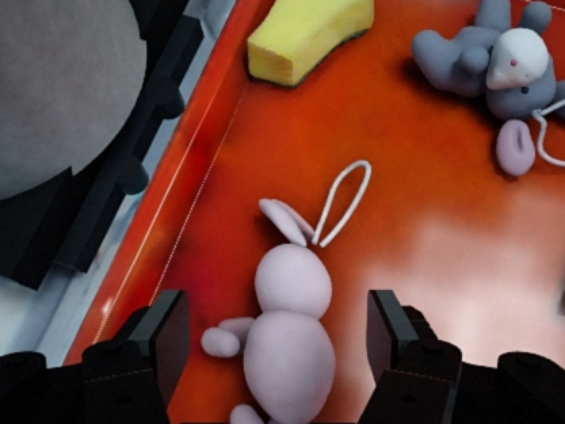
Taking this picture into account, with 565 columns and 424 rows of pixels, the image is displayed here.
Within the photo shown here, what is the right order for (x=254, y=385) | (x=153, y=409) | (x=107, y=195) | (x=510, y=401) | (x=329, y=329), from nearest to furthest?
(x=153, y=409)
(x=510, y=401)
(x=254, y=385)
(x=329, y=329)
(x=107, y=195)

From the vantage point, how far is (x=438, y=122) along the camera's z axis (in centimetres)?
26.0

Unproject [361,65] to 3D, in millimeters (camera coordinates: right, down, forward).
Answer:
(40, -74, 274)

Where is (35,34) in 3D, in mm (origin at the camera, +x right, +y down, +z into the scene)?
(-85, -62, 189)

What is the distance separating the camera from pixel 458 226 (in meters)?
0.241

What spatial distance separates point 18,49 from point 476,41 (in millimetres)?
186

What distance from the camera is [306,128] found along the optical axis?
10.35 inches

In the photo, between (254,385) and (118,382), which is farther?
(254,385)

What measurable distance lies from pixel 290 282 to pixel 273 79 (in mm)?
111

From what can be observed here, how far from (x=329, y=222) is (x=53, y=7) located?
13.9 centimetres

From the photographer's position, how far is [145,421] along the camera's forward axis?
0.084 m

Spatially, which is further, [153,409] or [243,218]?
[243,218]

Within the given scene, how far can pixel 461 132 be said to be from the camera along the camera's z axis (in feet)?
0.845

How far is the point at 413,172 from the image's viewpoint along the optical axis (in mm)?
251

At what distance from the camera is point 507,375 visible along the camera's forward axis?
0.108m

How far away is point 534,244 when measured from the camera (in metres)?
0.236

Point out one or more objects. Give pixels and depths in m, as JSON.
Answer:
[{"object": "gray plush toy", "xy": [520, 69], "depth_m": 0.225}, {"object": "pink plush toy", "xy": [298, 278], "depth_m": 0.205}, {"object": "yellow sponge", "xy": [325, 12], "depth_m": 0.257}]

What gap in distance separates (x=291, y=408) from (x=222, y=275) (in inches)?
2.69
